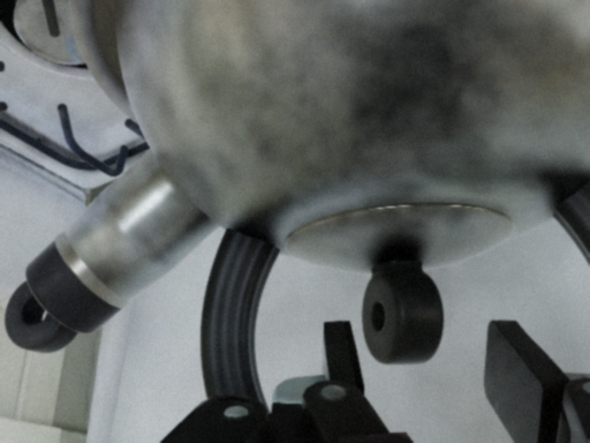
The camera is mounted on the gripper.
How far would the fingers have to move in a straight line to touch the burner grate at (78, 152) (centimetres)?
roughly 37.3 cm

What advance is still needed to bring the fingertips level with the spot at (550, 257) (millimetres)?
Around 228 mm to go.

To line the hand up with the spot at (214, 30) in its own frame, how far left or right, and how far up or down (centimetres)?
Go 5.2 cm to the left and 8.4 cm up.

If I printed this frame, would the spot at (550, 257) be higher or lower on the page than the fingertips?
The spot at (550, 257) is higher in the frame.

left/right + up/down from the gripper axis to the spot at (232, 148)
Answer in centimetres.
In the gripper frame, pointing the fingers straight at the spot at (232, 148) calls for a shift of 4.9 cm to the left and 5.4 cm up.

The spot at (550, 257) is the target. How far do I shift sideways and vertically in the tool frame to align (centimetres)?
The alignment correction needed for the spot at (550, 257) in the gripper's frame is 13.3 cm to the right and 3.9 cm down.

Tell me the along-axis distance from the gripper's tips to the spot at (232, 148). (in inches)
Close to 0.6 in.

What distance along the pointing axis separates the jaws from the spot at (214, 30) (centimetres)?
Something like 0.7 cm.

